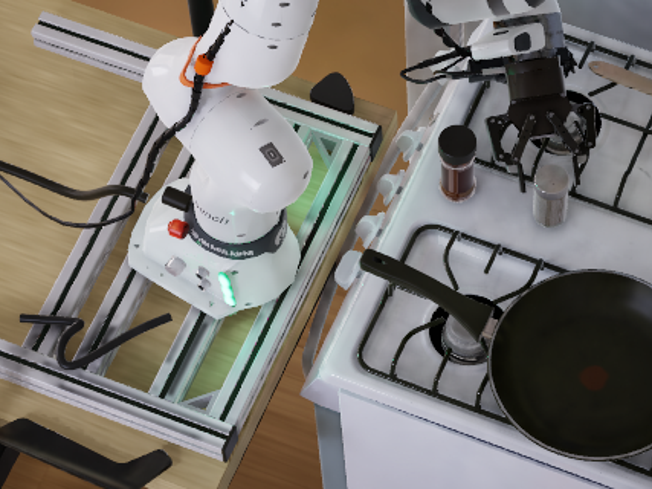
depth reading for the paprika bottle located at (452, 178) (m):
3.6
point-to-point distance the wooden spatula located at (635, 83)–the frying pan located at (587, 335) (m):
0.4
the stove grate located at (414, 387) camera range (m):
3.6
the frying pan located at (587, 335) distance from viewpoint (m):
3.6
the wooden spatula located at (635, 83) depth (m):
3.7
